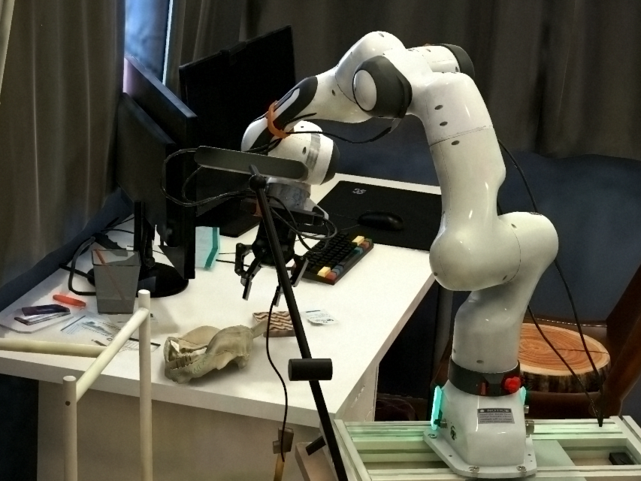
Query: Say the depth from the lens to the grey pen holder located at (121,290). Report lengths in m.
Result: 3.46
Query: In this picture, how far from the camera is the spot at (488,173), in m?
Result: 2.77
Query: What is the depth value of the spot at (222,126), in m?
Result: 3.95
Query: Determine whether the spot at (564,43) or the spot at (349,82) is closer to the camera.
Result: spot at (349,82)
